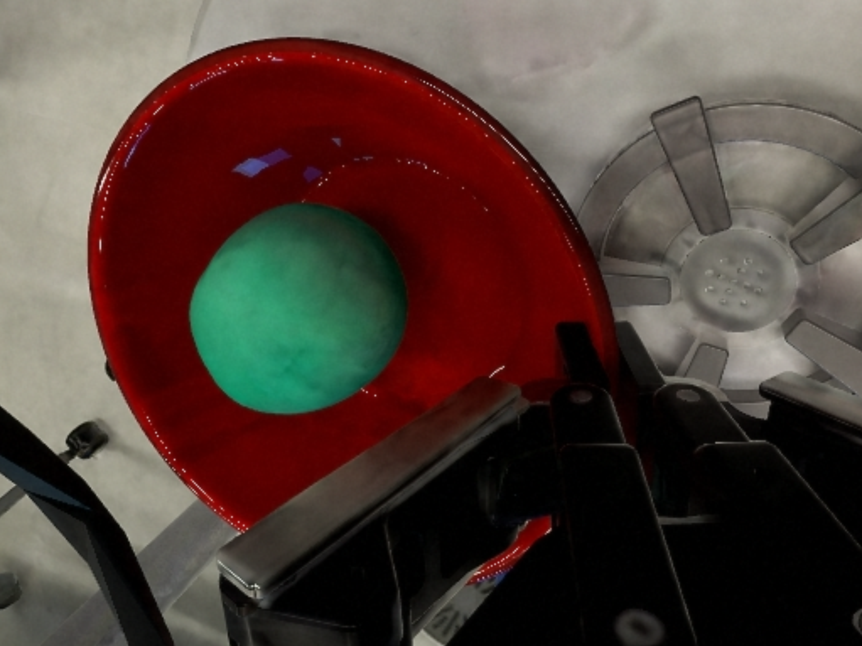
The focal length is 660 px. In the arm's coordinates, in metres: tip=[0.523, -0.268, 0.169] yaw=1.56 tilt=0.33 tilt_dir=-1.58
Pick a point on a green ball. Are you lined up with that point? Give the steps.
Green ball: pixel (279, 287)
Spot straight below the gripper: (630, 246)
Gap right in the image ≈ -0.078 m
Gap up in the image ≈ 0.018 m, ignoring height (the point only appears below the landing spot because of the viewpoint)
Image right, in the arm's axes = (cos(yaw), sin(yaw)) = (cos(1.56), sin(1.56)) = (0.011, 1.000)
Image up, in the arm's axes = (-sin(yaw), cos(yaw)) = (-1.000, 0.011)
Move = gap right × image right + gap up × image up = -0.078 × (0.011, 1.000) + 0.018 × (-1.000, 0.011) = (-0.019, -0.078) m
New position = tip + move = (0.523, -0.268) + (-0.019, -0.078) = (0.504, -0.346) m
Length of the move = √((-0.019)² + (-0.078)²) = 0.080 m
Lined up (within 0.02 m)? 0.080 ≥ 0.02, so no
